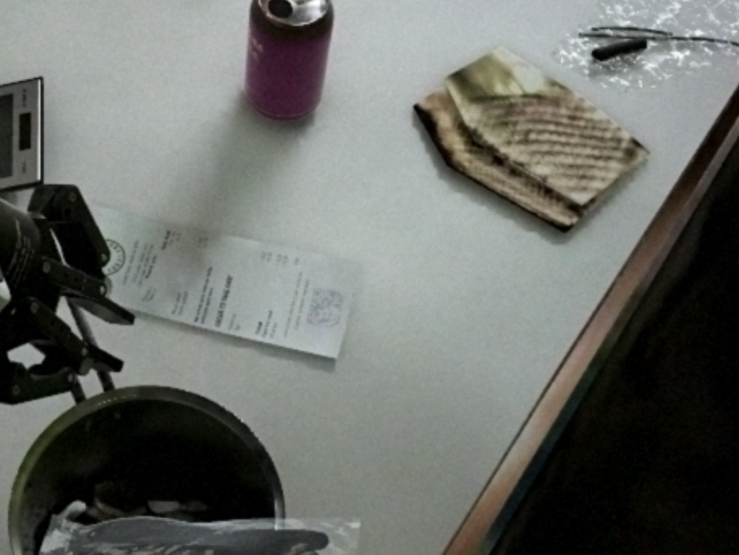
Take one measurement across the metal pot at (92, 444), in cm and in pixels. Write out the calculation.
True size ≈ 15.3 cm
Opposite edges: (17, 469), (256, 435)
Size in pixels = √((256 − 17)² + (469 − 435)²) = 241 px
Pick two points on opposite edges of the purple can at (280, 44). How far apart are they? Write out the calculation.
True size ≈ 6.4 cm
Opposite edges: (247, 42), (329, 49)
Size in pixels = √((329 − 247)² + (49 − 42)²) = 82 px
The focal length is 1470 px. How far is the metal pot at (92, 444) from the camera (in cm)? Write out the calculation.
Depth = focal length × true size / size in pixels = 1470 × 15.3 / 241 = 93.3 cm
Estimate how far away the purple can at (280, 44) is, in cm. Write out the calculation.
Depth = focal length × true size / size in pixels = 1470 × 6.4 / 82 = 114.7 cm
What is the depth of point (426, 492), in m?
1.037
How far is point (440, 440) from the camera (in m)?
1.058
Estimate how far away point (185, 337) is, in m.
1.099
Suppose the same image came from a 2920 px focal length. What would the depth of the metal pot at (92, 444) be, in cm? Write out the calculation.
Depth = focal length × true size / size in pixels = 2920 × 15.3 / 241 = 185.4 cm
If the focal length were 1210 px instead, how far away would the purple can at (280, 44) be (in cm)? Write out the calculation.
Depth = focal length × true size / size in pixels = 1210 × 6.4 / 82 = 94.4 cm
